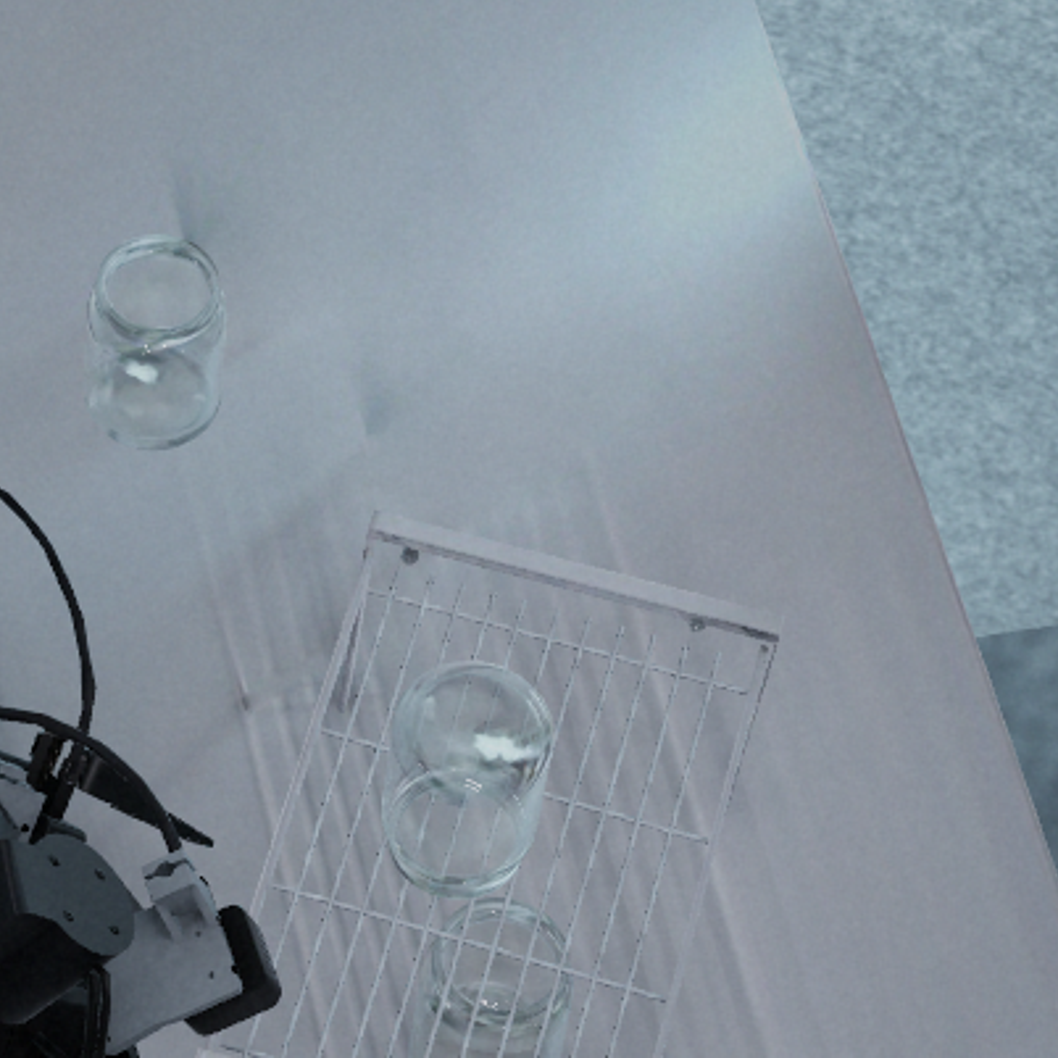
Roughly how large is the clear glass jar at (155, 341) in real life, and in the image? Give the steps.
Real span ~ 12.6 cm
Edges: (155, 234), (155, 450)
Apparent span = 450 - 234 = 216 px
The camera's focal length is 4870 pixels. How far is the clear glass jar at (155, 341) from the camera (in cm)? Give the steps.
Distance from the camera = focal length * real span / apparent span = 4870 * 12.6 / 216 = 284.1 cm
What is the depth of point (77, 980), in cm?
197.8
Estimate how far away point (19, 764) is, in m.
2.47
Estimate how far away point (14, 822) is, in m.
2.39
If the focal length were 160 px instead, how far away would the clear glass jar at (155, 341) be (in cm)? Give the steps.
Distance from the camera = focal length * real span / apparent span = 160 * 12.6 / 216 = 9.3 cm
